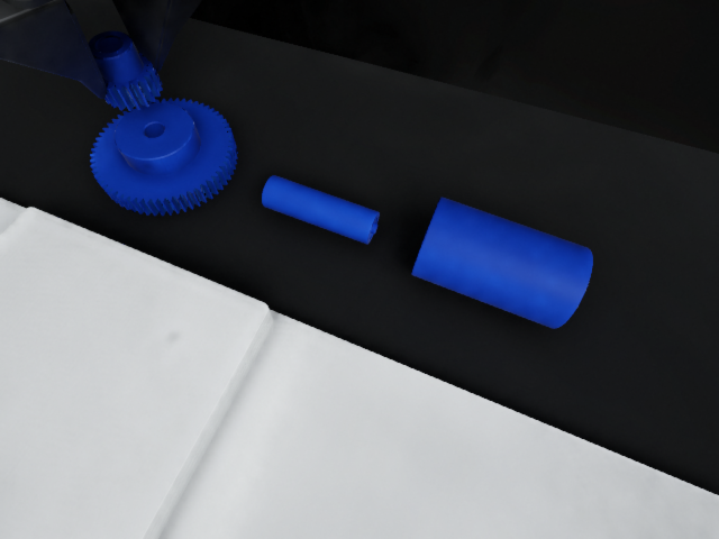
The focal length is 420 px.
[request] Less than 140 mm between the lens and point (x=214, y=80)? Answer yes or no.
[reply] No.
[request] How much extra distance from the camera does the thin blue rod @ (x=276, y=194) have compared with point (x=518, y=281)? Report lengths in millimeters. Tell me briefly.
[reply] by 30 mm
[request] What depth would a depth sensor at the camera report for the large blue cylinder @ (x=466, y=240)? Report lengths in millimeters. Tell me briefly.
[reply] Somewhere near 148 mm.
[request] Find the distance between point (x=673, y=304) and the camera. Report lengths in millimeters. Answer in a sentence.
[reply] It's 175 mm away.
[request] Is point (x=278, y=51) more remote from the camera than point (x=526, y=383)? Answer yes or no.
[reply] Yes.
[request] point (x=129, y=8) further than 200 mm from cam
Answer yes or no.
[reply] No.
